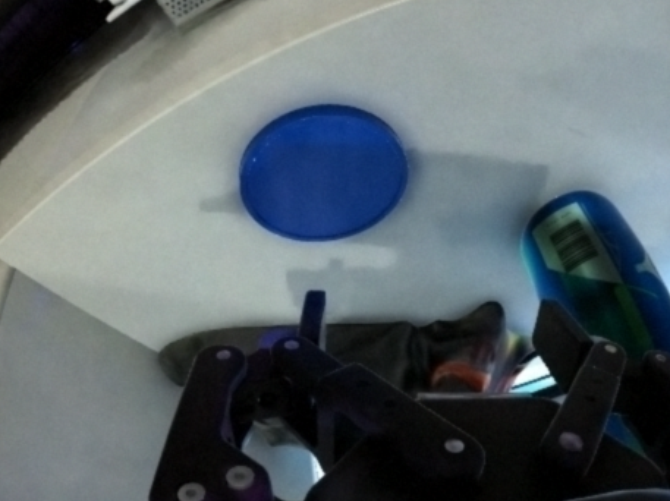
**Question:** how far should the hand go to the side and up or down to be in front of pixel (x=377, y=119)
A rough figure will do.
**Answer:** Left by 2 cm, up by 7 cm

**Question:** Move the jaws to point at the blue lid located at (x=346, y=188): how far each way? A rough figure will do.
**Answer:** Left by 4 cm, up by 4 cm

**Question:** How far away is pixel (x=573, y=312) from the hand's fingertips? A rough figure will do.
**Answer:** 8 cm

